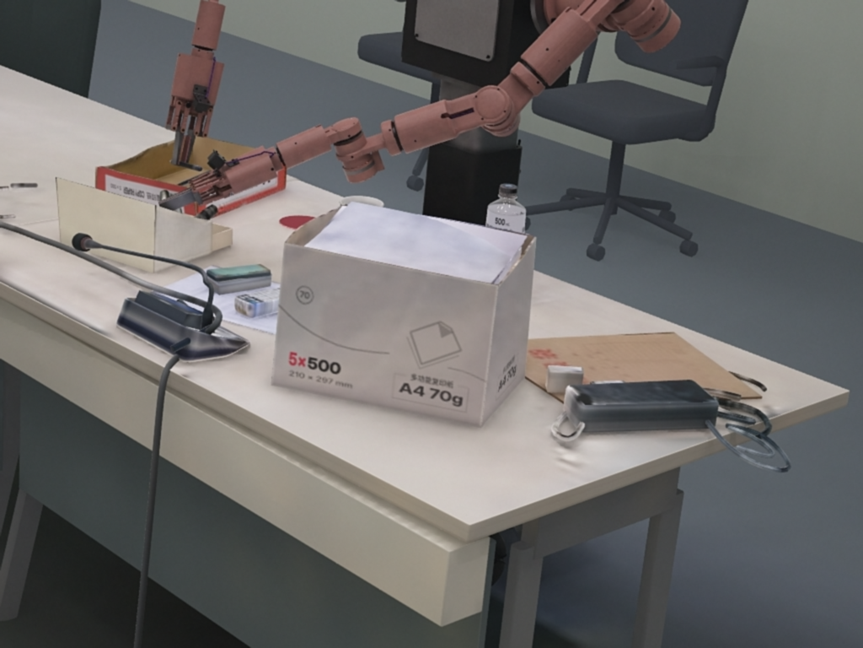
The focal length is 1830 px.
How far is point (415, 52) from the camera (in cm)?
358.9
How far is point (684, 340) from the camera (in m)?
3.025
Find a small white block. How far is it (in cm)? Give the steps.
Location: (564, 375)
Endpoints: (546, 378), (583, 381)
Span in the image = sqrt((583 - 546)**2 + (381 - 378)**2) = 37 px
Real span ~ 5.5 cm
Distance from the camera = focal length * real span / span in the image = 1830 * 5.5 / 37 = 272.0 cm
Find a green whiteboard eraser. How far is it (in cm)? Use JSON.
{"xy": [224, 277], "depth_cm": 303.4}
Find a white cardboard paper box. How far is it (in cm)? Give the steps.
Location: (426, 342)
Endpoints: (279, 292), (528, 334)
Span in the image = sqrt((528 - 279)**2 + (334 - 292)**2) = 253 px
Real span ~ 38.0 cm
Distance from the camera = focal length * real span / span in the image = 1830 * 38.0 / 253 = 274.9 cm
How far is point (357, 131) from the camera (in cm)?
313.7
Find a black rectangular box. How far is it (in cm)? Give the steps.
Location: (679, 411)
Endpoints: (563, 408), (718, 403)
Span in the image = sqrt((718 - 563)**2 + (408 - 403)**2) = 155 px
Real span ~ 22.7 cm
Distance from the camera = focal length * real span / span in the image = 1830 * 22.7 / 155 = 268.0 cm
